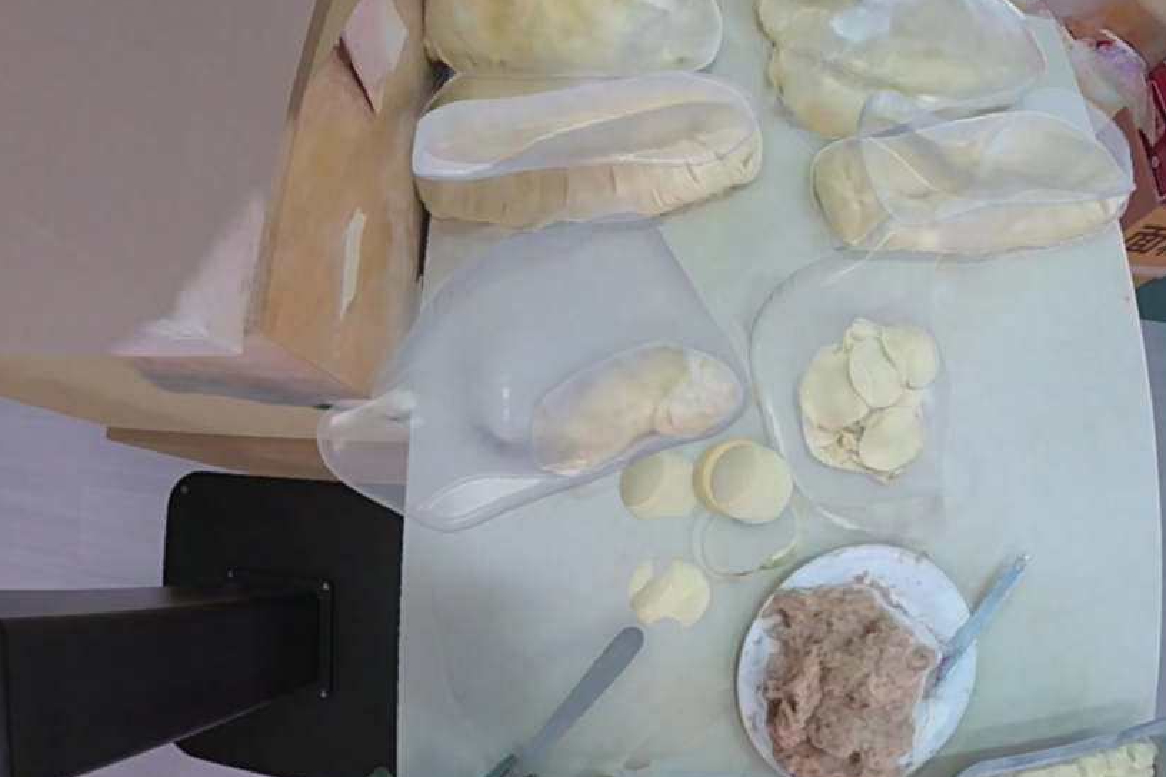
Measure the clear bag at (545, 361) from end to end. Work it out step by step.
Physical size ≈ 33.2 cm
Opposite edges: (318, 448), (702, 303)
Size in the image = √((702 - 318)² + (448 - 303)²) = 410 px
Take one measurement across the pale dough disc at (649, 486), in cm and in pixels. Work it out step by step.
Physical size ≈ 6.4 cm
Opposite edges: (620, 492), (691, 480)
Size in the image = √((691 - 620)² + (492 - 480)²) = 72 px
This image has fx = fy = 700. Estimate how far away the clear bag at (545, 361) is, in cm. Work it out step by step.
Depth = focal length · physical size / size in the image = 700 · 33.2 / 410 = 56.7 cm
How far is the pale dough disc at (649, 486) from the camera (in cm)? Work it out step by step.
Depth = focal length · physical size / size in the image = 700 · 6.4 / 72 = 62.2 cm
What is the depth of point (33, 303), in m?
0.21
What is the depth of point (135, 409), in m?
0.66
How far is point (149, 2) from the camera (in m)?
0.19
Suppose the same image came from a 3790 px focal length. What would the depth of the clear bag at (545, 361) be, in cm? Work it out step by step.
Depth = focal length · physical size / size in the image = 3790 · 33.2 / 410 = 306.9 cm
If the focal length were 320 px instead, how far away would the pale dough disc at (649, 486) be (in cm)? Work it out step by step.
Depth = focal length · physical size / size in the image = 320 · 6.4 / 72 = 28.4 cm
